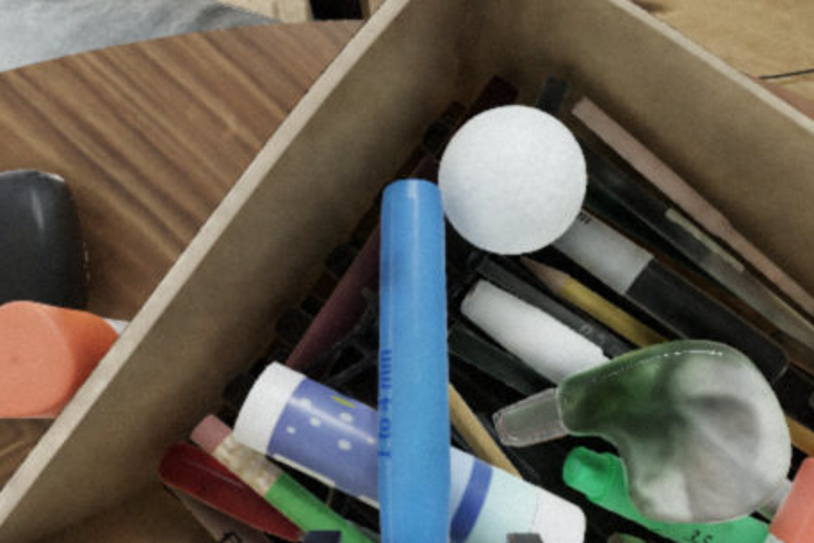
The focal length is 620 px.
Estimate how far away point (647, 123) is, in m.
0.185
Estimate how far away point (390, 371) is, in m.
0.150
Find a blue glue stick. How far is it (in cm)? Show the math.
Location: (298, 406)
Opposite edges: (303, 471), (341, 393)
Span in the image = √((341 - 303)² + (471 - 393)²) = 87 px
True span ≈ 2.2 cm
Distance from the camera = focal length × true span / span in the image = 620 × 2.2 / 87 = 15.7 cm
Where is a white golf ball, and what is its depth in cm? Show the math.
Location: (494, 177)
Opposite edges: (438, 179), (586, 179)
Span in the image = 586 - 438 = 148 px
True span ≈ 4.1 cm
Distance from the camera = focal length × true span / span in the image = 620 × 4.1 / 148 = 17.2 cm
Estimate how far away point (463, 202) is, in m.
0.167
